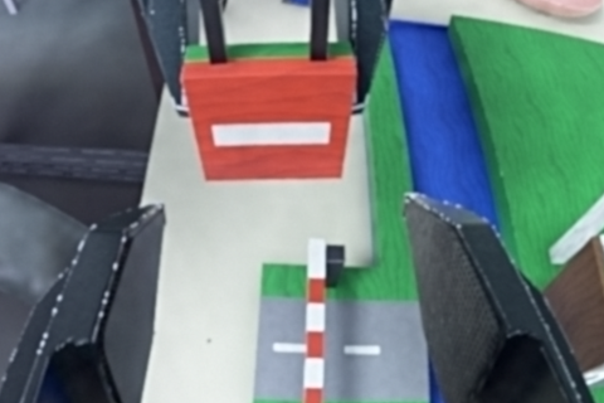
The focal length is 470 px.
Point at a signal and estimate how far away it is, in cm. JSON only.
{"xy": [293, 120], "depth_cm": 10.9}
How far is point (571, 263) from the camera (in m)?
0.205
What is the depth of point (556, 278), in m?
0.223
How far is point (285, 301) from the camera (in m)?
0.270
